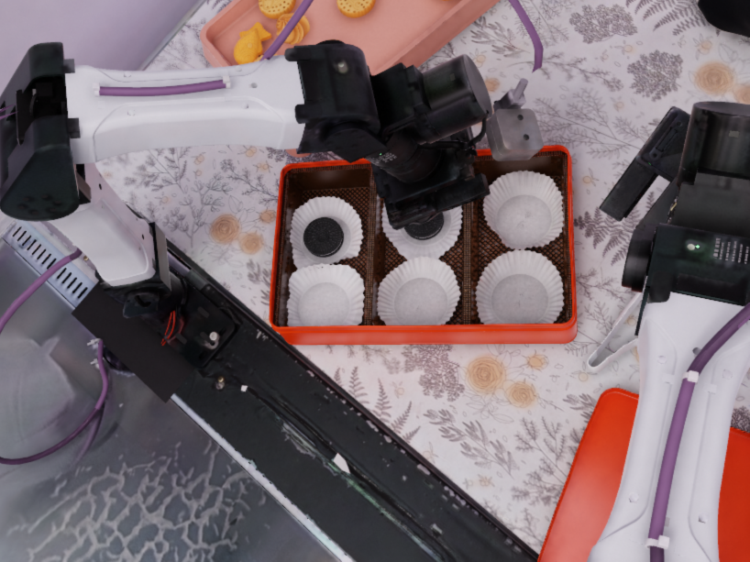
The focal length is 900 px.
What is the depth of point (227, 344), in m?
1.05
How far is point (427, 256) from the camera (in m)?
1.01
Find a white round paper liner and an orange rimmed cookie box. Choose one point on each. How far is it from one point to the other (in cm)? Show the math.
White round paper liner: at (512, 294), depth: about 97.1 cm
Orange rimmed cookie box: at (357, 334), depth: about 97.1 cm
Gap across the image: about 17.3 cm
Depth gap = 97.1 - 97.1 = 0.0 cm
Straight-line distance = sqrt(gap across the image^2 + depth gap^2) = sqrt(17.3^2 + 0.0^2) = 17.3 cm
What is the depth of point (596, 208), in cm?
97.9
